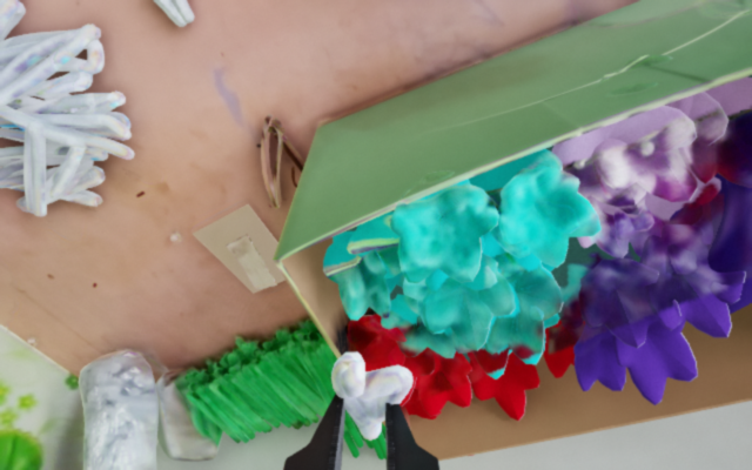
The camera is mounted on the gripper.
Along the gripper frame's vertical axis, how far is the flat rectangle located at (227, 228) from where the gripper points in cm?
up: 0.1 centimetres
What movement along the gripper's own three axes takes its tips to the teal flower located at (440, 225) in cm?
right: 2.6 centimetres, then up: 6.0 centimetres, then forward: 1.5 centimetres
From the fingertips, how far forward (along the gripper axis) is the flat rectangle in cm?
~17.0 centimetres
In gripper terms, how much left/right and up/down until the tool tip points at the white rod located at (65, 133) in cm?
left: 18.3 centimetres, then up: 7.7 centimetres
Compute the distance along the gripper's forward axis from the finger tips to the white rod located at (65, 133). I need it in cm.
~12.9 centimetres
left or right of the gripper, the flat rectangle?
left
